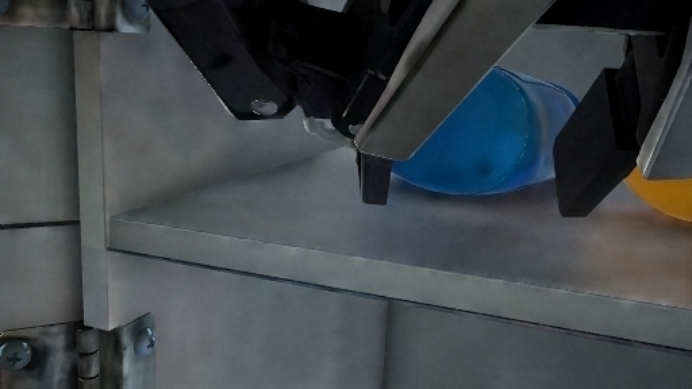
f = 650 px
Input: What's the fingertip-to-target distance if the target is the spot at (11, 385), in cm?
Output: 13.9
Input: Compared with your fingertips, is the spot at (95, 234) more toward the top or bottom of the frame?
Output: bottom
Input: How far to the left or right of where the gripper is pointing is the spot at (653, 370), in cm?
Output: right 16.3
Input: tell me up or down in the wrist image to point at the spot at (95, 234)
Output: down
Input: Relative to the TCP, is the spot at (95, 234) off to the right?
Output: no
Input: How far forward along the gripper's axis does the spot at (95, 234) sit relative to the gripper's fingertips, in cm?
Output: 1.2
